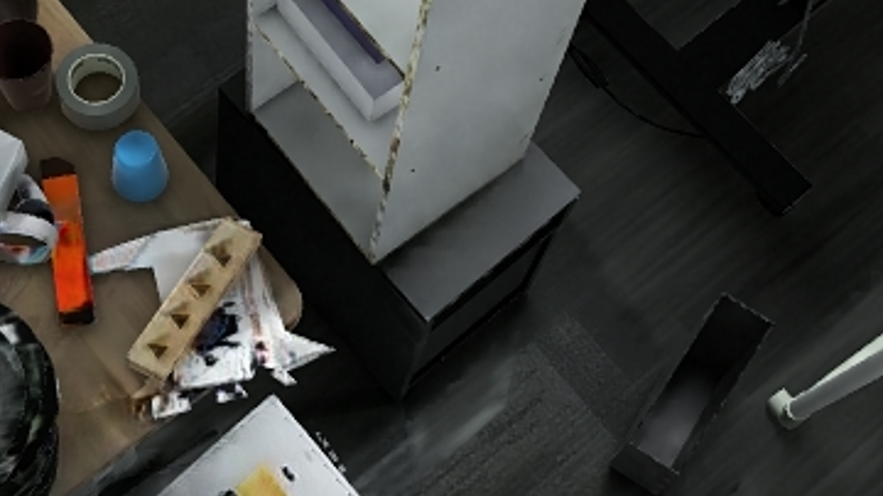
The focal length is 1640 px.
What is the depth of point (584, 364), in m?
2.85
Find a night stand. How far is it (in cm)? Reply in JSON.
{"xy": [447, 256], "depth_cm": 240.7}
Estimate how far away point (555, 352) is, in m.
2.85
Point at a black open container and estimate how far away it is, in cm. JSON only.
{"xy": [685, 389], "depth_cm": 283.5}
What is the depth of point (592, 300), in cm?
289.9
